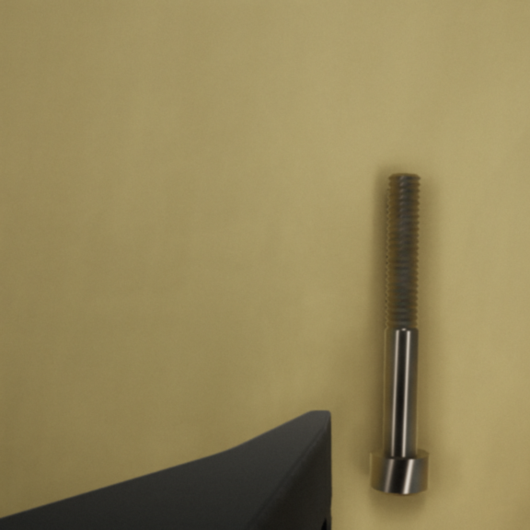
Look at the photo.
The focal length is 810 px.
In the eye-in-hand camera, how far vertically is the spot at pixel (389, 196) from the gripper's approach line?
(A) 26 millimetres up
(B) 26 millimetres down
A
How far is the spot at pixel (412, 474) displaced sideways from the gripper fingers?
2 millimetres to the left.
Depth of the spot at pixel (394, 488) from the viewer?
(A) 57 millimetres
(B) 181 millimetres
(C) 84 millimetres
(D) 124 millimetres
D
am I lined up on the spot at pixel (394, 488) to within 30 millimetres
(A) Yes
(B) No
A
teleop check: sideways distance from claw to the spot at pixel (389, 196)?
5 millimetres to the left.
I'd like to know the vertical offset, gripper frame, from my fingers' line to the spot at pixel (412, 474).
13 millimetres down.
